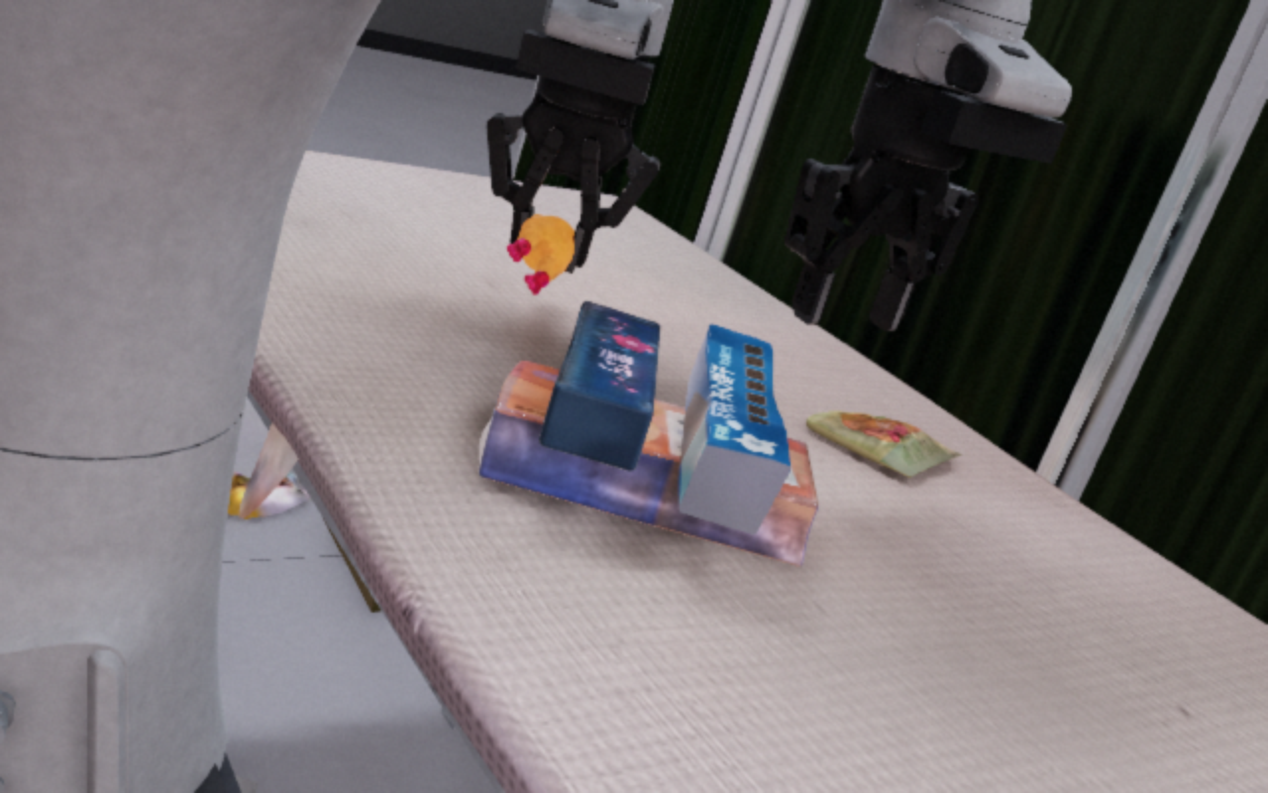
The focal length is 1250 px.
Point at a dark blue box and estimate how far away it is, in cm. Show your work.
Pixel: (595, 385)
Opposite edges: (559, 371), (653, 400)
Apparent size = √((653 - 559)² + (400 - 371)²) = 98 px
True size ≈ 5.5 cm
Depth = focal length · true size / apparent size = 1250 · 5.5 / 98 = 70.2 cm
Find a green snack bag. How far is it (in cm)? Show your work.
Pixel: (894, 435)
Opposite edges: (820, 412), (939, 463)
Apparent size = √((939 - 820)² + (463 - 412)²) = 129 px
True size ≈ 9.8 cm
Depth = focal length · true size / apparent size = 1250 · 9.8 / 129 = 95.0 cm
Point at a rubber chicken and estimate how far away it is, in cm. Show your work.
Pixel: (555, 244)
Opposite edges: (523, 226), (562, 272)
Apparent size = √((562 - 523)² + (272 - 226)²) = 60 px
True size ≈ 4.5 cm
Depth = focal length · true size / apparent size = 1250 · 4.5 / 60 = 93.8 cm
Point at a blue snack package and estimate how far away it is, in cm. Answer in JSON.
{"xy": [732, 375], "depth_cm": 77.9}
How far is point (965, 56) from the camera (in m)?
0.72
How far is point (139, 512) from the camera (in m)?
0.37
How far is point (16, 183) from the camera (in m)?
0.31
